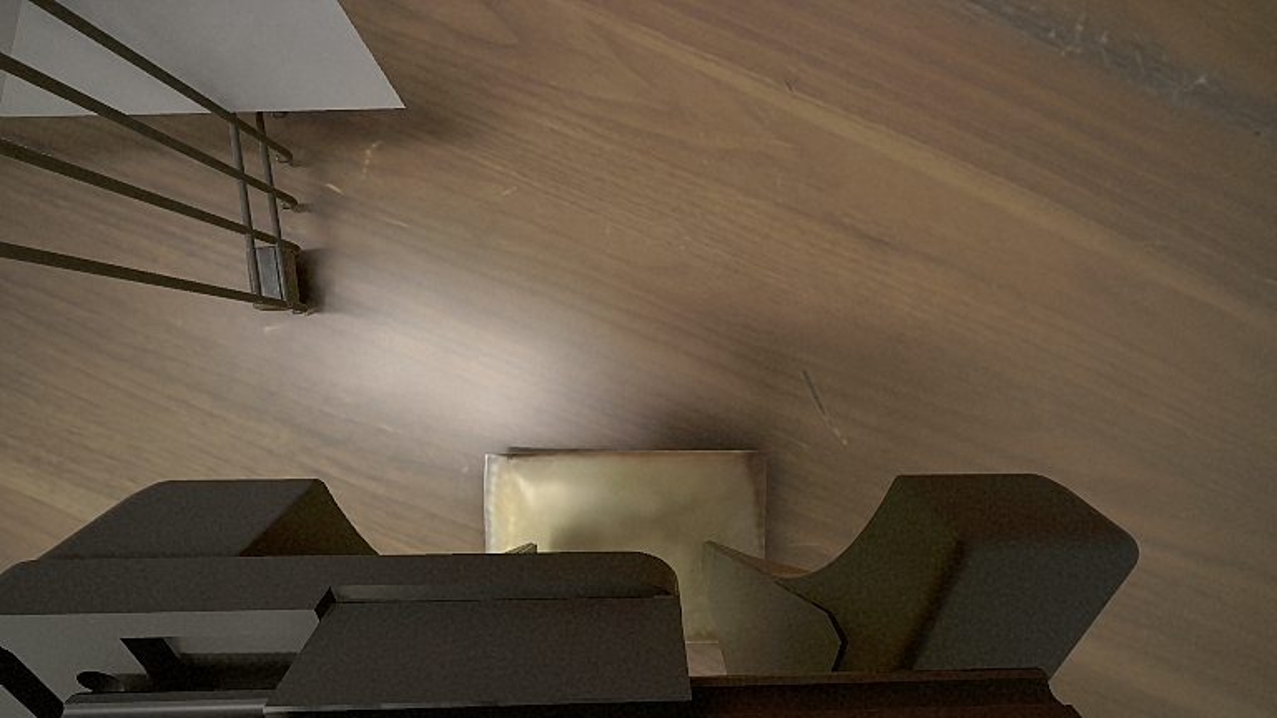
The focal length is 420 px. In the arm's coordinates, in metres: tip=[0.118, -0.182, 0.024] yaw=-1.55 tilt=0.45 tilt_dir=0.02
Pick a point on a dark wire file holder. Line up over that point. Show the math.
Dark wire file holder: at (265, 273)
Spot straight below the gripper: (621, 538)
Error right in the picture ≈ -0.138 m
Error up in the picture ≈ 0.102 m
Picture right, in the arm's axes = (cos(yaw), sin(yaw)) = (cos(-1.55), sin(-1.55)) = (0.021, -1.000)
Picture up, in the arm's axes = (-sin(yaw), cos(yaw)) = (1.000, 0.021)
Move = error right × picture right + error up × picture up = -0.138 × (0.021, -1.000) + 0.102 × (1.000, 0.021) = (0.099, 0.140) m
Target = tip + move = (0.118, -0.182) + (0.099, 0.140) = (0.217, -0.042) m
Distance to move = √(0.099² + 0.140²) = 0.171 m
Lined up to begin with (within 0.02 m)? 0.171 ≥ 0.02, so no
